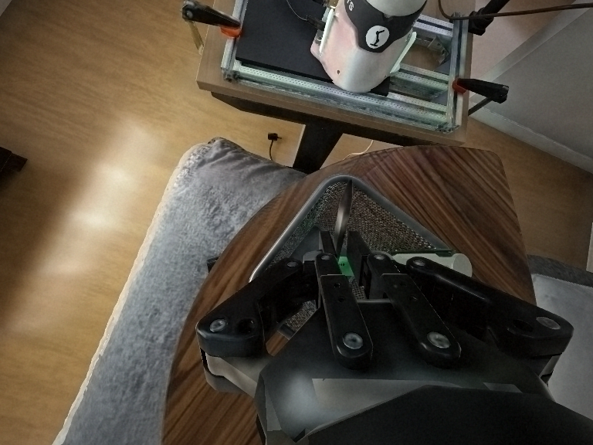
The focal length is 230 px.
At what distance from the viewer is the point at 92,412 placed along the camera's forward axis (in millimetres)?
614

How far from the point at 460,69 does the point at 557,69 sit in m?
1.08

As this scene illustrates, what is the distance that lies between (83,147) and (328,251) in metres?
1.47

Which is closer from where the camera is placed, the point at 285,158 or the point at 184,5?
the point at 184,5

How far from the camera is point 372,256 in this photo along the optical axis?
0.13 meters

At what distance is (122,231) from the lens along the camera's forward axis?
1.09 meters

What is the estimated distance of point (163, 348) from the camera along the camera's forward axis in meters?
0.64

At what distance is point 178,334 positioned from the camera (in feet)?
2.14

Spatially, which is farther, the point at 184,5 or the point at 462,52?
the point at 462,52

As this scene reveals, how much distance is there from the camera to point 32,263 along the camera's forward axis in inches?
40.27

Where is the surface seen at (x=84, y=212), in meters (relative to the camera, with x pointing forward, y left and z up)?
(1.078, 0.980, 0.045)

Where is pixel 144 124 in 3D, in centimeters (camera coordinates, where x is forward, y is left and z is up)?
(116.8, 76.4, 48.9)

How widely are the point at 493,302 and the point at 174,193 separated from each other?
798 mm

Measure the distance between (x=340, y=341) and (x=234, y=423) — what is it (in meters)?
0.21

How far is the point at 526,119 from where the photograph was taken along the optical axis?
1.36m

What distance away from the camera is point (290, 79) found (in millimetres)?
456

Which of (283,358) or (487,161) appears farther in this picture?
(487,161)
